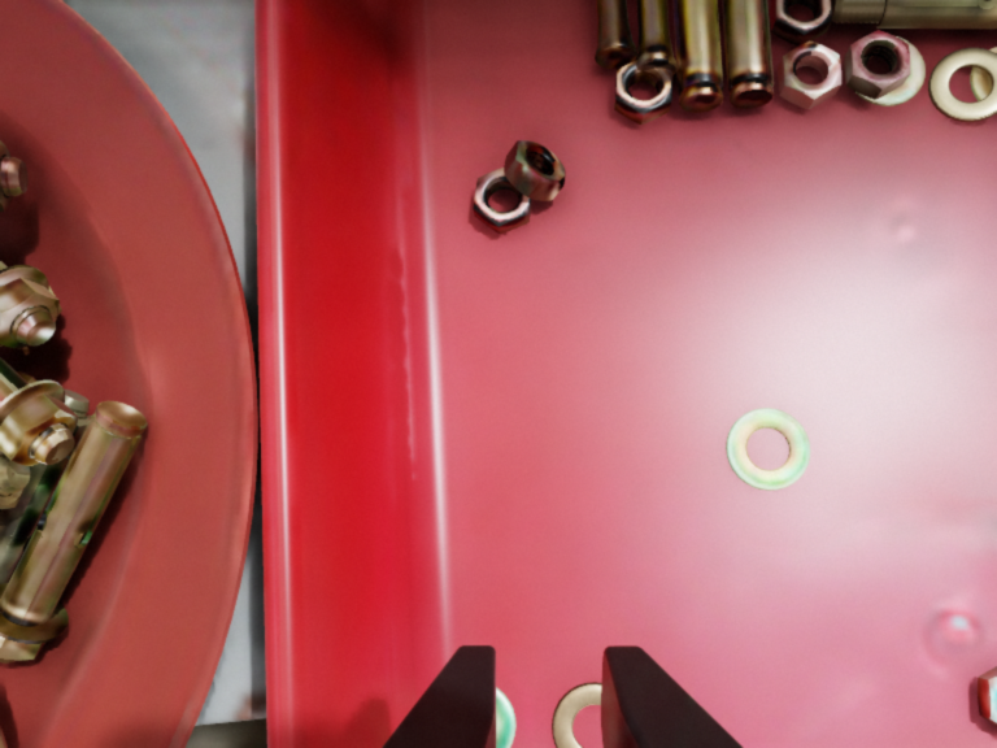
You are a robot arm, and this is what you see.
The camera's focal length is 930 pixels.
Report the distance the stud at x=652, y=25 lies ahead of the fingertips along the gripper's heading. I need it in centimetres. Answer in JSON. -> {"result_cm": 12.0}
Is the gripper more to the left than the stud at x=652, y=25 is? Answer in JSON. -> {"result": true}
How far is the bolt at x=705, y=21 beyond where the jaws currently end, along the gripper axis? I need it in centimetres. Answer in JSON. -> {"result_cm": 11.8}
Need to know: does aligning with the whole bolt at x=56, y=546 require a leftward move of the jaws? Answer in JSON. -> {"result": true}
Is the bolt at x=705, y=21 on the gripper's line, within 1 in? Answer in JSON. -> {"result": false}
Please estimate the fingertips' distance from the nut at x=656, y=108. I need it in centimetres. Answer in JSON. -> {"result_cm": 13.0}
